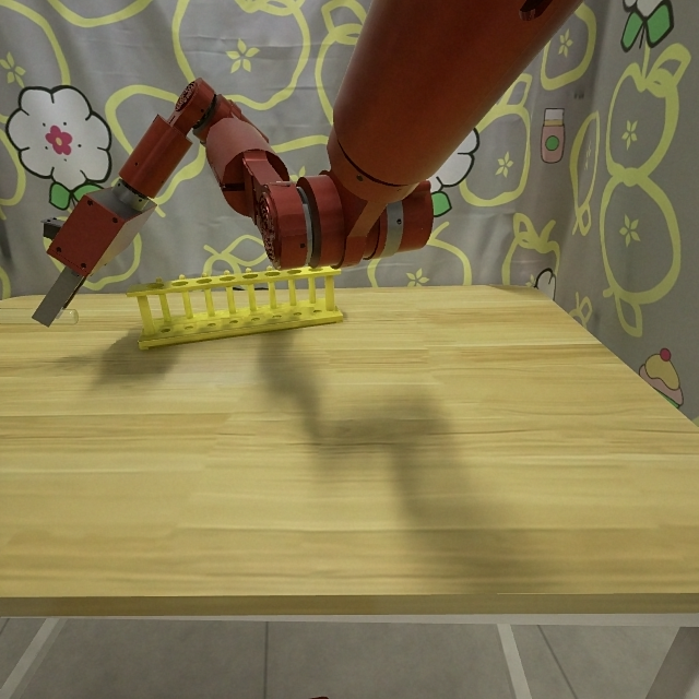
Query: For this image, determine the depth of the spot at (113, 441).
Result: ~42.7 cm
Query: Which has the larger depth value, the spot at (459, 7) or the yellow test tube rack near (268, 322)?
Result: The yellow test tube rack near (268, 322)
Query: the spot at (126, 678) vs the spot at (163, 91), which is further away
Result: The spot at (126, 678)
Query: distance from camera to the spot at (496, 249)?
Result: ~78.6 cm
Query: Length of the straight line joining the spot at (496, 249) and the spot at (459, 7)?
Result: ~68.7 cm
